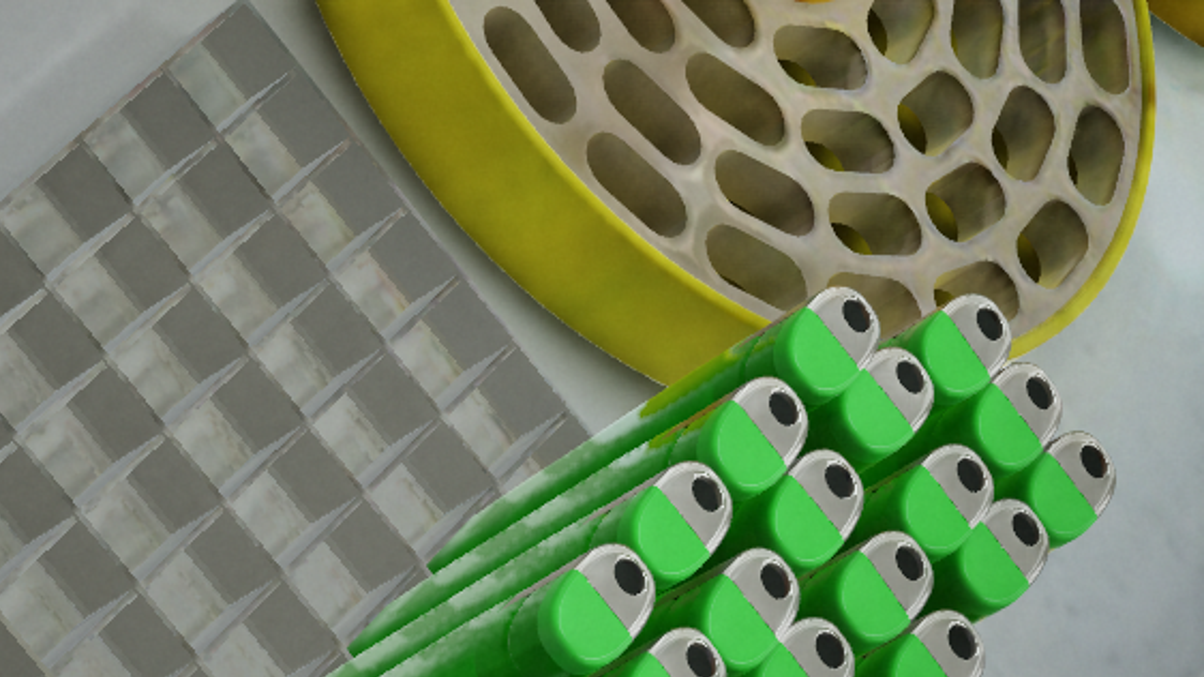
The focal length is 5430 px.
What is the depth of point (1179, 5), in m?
0.89
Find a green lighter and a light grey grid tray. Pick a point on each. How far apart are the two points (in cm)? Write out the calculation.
Green lighter: at (977, 337), depth ≈ 69.7 cm
Light grey grid tray: at (187, 277), depth ≈ 71.2 cm
Offset in the image plane ≈ 10.3 cm
Depth offset = 71.2 − 69.7 = 1.5 cm
Straight-line distance = √(offset in the image plane² + depth offset²) = √(10.3² + 1.5²) = 10.4 cm
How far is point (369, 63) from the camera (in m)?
0.76
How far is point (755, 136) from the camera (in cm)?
79.3
